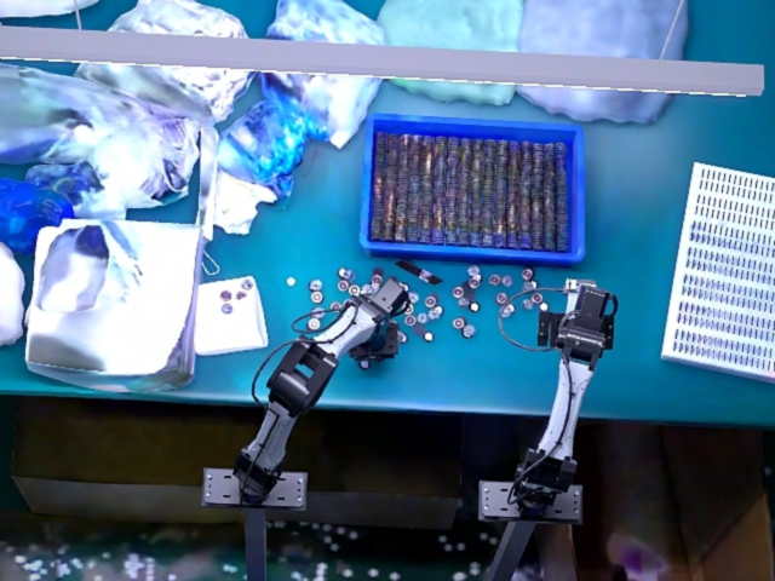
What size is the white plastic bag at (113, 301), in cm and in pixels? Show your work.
True size ~ 35.7 cm
Edge pixels: (108, 390), (118, 220)
Size in pixels = sqrt((118 - 108)**2 + (390 - 220)**2) = 170 px
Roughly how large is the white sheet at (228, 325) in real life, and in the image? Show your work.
True size ~ 15.7 cm
Edge pixels: (222, 281), (232, 352)
Size in pixels = sqrt((232 - 222)**2 + (352 - 281)**2) = 72 px
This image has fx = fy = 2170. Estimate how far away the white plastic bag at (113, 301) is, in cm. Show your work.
Distance = focal length * true size / size in pixels = 2170 * 35.7 / 170 = 455.7 cm
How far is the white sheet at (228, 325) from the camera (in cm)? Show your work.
Distance = focal length * true size / size in pixels = 2170 * 15.7 / 72 = 473.2 cm
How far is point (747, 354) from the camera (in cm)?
450.4
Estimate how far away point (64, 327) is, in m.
4.402
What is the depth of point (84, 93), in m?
4.541
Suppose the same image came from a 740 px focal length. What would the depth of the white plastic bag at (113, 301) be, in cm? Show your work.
Distance = focal length * true size / size in pixels = 740 * 35.7 / 170 = 155.4 cm
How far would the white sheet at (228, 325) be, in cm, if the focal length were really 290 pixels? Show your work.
Distance = focal length * true size / size in pixels = 290 * 15.7 / 72 = 63.2 cm
